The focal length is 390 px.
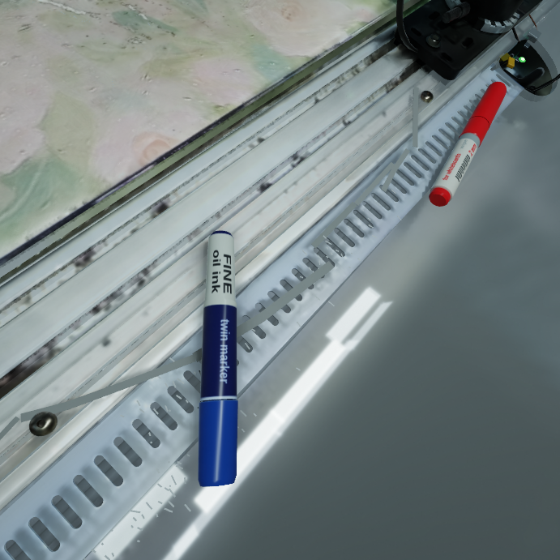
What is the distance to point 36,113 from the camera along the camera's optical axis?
254 millimetres

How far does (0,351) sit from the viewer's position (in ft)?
0.672

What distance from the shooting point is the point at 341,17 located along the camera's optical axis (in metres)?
0.339

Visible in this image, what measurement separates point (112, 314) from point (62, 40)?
20.6 cm

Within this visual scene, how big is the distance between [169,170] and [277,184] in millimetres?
80

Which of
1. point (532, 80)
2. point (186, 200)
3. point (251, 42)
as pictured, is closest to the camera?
point (186, 200)

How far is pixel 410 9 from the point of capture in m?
0.397

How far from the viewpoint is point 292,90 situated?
0.329 meters

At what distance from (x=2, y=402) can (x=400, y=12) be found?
376 mm

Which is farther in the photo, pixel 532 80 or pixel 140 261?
pixel 532 80

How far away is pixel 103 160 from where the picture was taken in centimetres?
25.1

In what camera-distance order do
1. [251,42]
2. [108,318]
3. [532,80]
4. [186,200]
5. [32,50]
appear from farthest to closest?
[532,80] → [251,42] → [32,50] → [186,200] → [108,318]

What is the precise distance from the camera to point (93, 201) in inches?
9.45

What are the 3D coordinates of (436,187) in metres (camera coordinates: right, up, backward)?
(0.115, 0.067, -0.272)

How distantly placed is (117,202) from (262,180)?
9.9 cm

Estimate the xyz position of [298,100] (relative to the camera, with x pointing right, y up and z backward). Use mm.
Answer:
(16, 140, -296)

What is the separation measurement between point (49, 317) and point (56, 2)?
9.44 inches

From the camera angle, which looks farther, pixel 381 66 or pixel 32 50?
pixel 381 66

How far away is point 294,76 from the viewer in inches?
12.15

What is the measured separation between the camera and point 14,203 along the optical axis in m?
0.232

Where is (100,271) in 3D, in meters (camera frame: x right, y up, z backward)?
(-0.100, 0.006, -0.226)

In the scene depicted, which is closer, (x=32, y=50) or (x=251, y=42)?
(x=32, y=50)

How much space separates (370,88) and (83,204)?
23.7 centimetres
